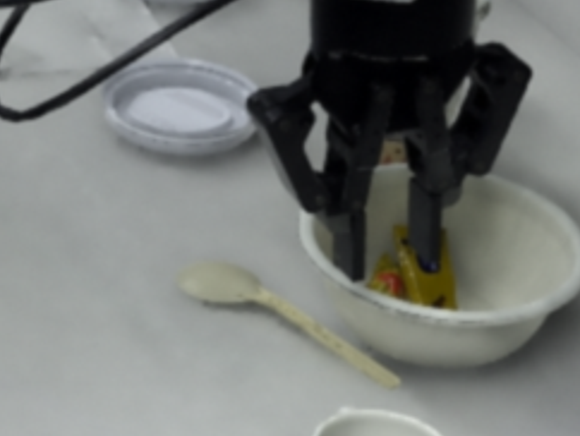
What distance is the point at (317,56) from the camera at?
1.04 metres.

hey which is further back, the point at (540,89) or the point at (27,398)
The point at (540,89).

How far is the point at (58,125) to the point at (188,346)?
0.24 metres.

